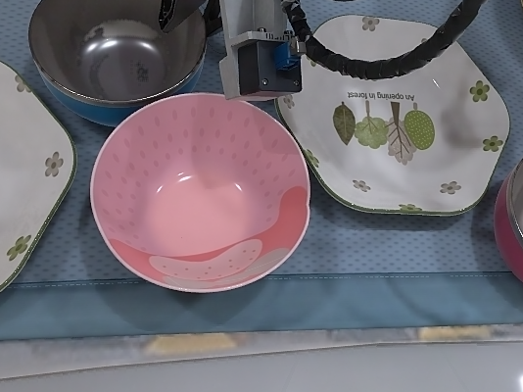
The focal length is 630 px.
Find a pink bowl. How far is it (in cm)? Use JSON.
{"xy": [243, 181], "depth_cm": 46.4}
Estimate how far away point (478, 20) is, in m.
0.624
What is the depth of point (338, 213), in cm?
48.3
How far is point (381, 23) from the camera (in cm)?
55.0
